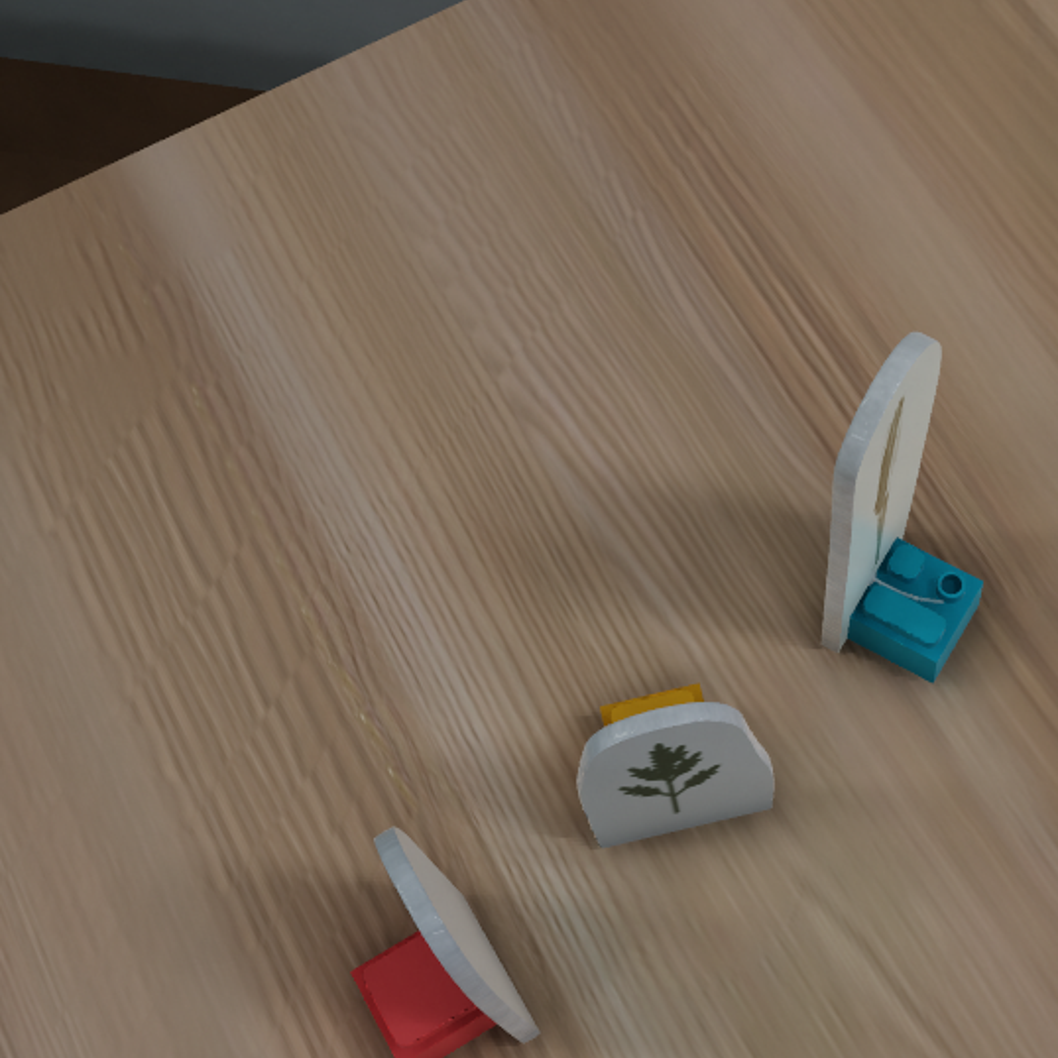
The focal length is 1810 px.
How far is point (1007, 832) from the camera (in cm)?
55.9
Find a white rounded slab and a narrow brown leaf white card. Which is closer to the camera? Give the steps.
White rounded slab: at (429, 986), depth ~ 52.1 cm
Narrow brown leaf white card: at (901, 581), depth ~ 57.4 cm
Comparison: 52.1 < 57.4
Closer: white rounded slab
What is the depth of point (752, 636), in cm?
58.9
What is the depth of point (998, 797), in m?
0.564
